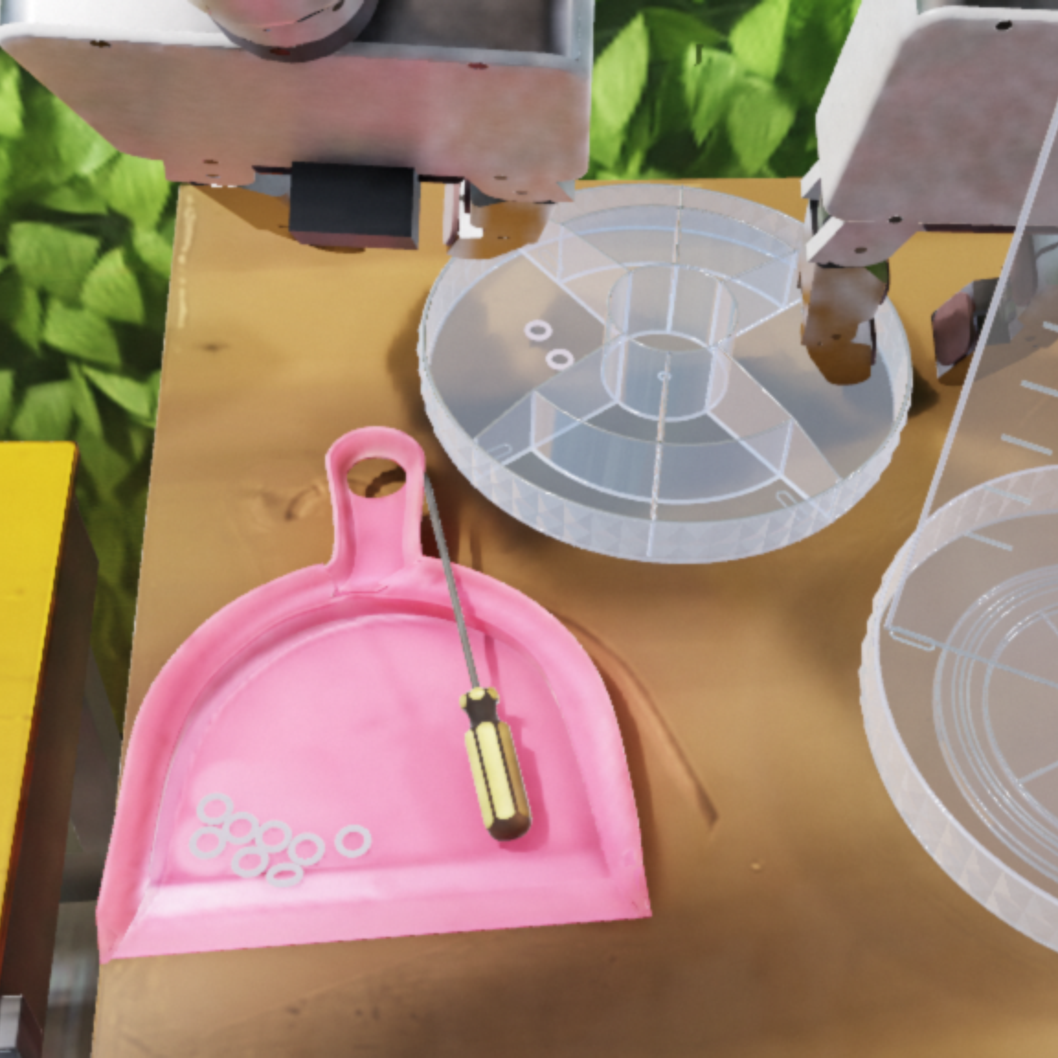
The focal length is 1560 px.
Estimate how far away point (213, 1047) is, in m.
0.517
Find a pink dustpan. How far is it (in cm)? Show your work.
Location: (366, 660)
Edges: (143, 703), (594, 665)
Apparent span = sqrt((594 - 143)^2 + (703 - 665)^2) = 453 px
Physical span: about 16.8 cm
Depth = focal length * physical span / apparent span = 1560 * 16.8 / 453 = 57.9 cm
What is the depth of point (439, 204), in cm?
80.9
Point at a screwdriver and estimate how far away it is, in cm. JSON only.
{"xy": [515, 821], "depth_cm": 56.1}
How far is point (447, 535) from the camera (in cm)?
66.8
